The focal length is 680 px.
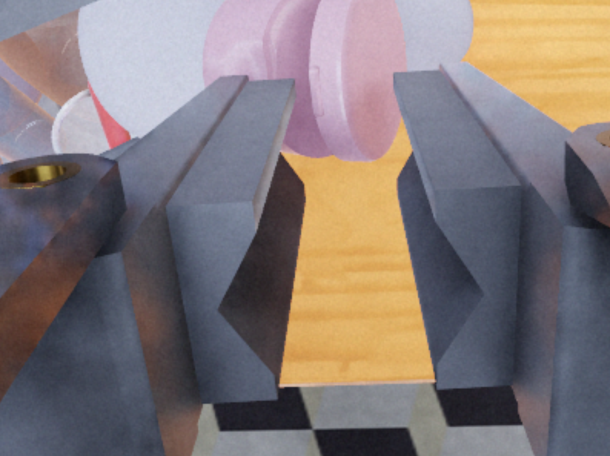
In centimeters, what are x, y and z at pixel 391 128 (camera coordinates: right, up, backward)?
(1.6, 1.8, -12.4)

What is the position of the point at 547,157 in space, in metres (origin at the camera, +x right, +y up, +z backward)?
(0.022, 0.007, -0.061)

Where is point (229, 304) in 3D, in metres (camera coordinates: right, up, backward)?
(-0.007, -0.007, -0.066)

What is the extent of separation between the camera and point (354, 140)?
10.9 cm

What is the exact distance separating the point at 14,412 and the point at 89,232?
0.018m

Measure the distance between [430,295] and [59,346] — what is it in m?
0.040

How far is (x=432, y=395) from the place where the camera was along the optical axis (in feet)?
3.427

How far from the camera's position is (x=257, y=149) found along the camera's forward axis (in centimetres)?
7.4

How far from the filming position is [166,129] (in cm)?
8.1

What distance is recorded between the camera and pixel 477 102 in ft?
0.271

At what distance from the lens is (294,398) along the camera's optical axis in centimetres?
107.8

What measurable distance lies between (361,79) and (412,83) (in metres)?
0.013

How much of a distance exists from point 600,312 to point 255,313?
3.5 centimetres

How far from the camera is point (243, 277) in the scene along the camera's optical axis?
0.073 meters

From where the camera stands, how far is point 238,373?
0.218 feet

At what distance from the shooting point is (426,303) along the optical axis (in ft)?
0.247

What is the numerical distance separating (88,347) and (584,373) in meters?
0.037
